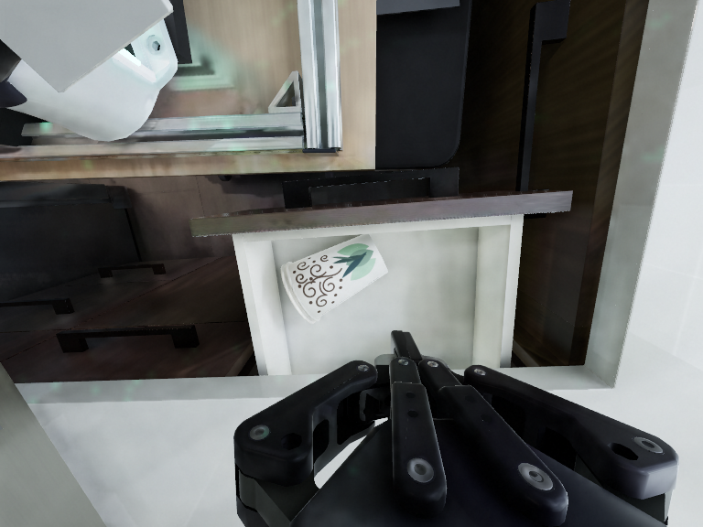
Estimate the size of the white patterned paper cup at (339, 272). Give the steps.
Real size ≈ 12.1 cm
Edge pixels: (290, 298), (379, 253)
Apparent size = sqrt((379 - 290)^2 + (298 - 253)^2) = 100 px
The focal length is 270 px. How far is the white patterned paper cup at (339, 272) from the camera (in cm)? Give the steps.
Depth = focal length * real size / apparent size = 270 * 12.1 / 100 = 32.7 cm
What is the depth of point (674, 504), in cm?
29.5
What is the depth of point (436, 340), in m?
0.420
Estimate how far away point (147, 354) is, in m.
0.401
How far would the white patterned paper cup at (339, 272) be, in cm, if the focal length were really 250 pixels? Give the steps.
Depth = focal length * real size / apparent size = 250 * 12.1 / 100 = 30.2 cm
